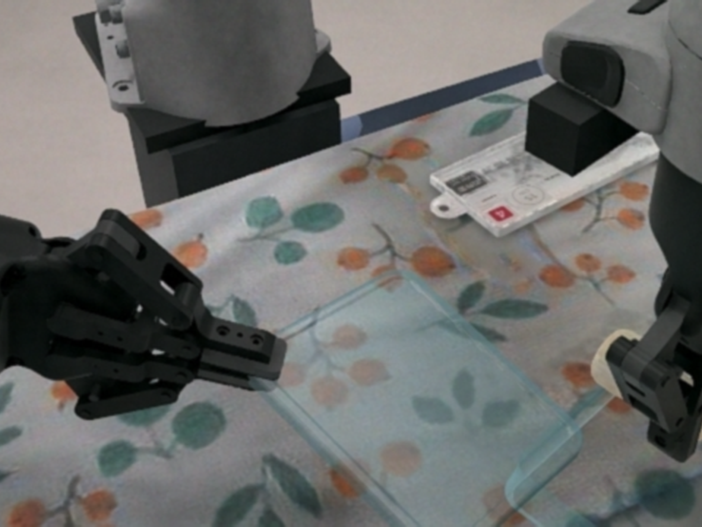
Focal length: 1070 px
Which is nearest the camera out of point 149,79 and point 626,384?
point 626,384
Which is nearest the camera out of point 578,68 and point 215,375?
point 578,68
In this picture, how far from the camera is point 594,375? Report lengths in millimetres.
522
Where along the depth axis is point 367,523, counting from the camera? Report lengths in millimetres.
555
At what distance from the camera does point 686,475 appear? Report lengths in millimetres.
571
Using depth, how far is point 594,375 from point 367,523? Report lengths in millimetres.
140
